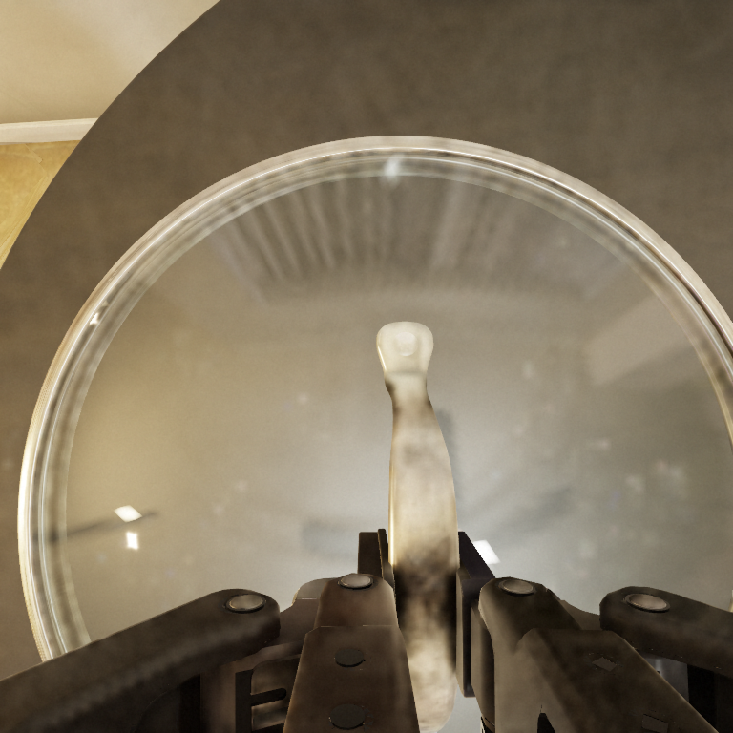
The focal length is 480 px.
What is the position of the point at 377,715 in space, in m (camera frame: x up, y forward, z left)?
(-0.030, 0.041, -0.001)

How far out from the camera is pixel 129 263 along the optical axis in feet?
0.517

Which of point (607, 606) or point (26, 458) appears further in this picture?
point (26, 458)

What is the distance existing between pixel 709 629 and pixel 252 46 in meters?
0.385

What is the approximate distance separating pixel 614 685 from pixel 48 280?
0.373 meters

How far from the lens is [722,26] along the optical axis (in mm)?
322

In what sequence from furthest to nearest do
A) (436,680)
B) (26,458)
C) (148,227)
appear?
(148,227), (26,458), (436,680)

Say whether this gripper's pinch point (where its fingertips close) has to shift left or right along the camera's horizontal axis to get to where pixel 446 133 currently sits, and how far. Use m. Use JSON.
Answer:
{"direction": "right", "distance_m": 0.042}

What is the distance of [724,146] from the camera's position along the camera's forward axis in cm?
31.8

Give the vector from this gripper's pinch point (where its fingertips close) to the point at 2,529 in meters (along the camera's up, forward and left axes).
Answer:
(-0.054, 0.189, 0.250)

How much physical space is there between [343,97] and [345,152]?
19.7 centimetres

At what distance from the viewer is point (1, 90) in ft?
2.998

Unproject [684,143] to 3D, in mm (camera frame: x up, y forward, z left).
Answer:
(149, 318, -212)

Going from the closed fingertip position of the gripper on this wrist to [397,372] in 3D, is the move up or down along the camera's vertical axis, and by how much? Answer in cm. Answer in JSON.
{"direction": "up", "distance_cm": 5.1}

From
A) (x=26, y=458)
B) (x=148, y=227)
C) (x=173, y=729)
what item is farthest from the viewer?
(x=148, y=227)

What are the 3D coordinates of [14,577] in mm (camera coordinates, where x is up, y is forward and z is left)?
(-138, 311, 229)

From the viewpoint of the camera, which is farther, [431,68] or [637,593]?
[431,68]

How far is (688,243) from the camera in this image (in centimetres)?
31.5

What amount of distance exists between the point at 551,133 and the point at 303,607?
13.27 inches

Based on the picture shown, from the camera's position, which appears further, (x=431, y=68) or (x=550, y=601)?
(x=431, y=68)

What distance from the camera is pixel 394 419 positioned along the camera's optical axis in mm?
110

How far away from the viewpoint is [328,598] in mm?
74

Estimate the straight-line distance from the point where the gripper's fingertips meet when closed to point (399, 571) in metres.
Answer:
0.033

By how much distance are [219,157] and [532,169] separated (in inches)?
9.33

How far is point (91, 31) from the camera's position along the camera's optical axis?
78.0 cm

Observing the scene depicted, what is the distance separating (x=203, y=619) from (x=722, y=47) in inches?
17.43

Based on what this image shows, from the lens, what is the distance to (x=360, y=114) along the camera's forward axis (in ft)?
1.057
